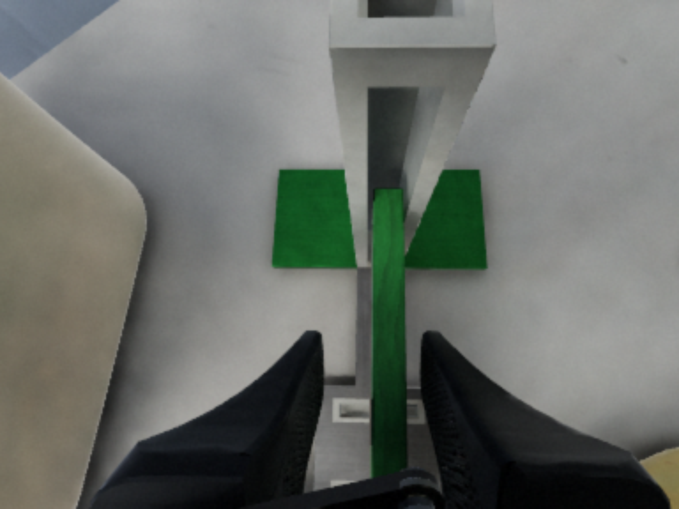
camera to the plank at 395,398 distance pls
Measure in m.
0.10 metres
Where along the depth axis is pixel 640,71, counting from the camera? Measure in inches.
9 inches
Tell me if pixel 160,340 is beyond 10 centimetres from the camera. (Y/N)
Y
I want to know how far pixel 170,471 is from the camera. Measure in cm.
5 centimetres
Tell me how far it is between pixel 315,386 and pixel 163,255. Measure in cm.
17 centimetres
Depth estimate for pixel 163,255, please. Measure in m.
0.23 metres
